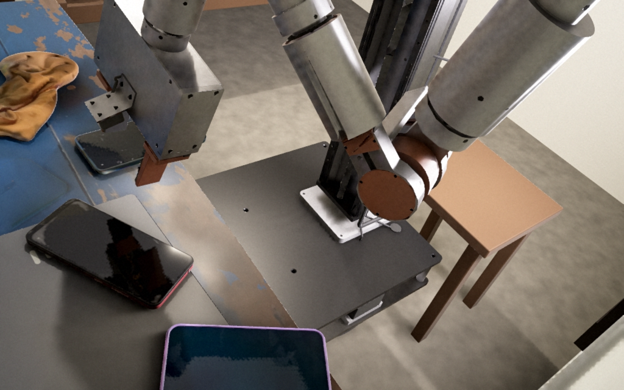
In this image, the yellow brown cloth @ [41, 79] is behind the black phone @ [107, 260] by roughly 8 inches.
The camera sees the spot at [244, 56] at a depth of 95 inches.
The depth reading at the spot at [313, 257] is 45 inches.
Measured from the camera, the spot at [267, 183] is 50 inches away.
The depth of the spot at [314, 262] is 44 inches.
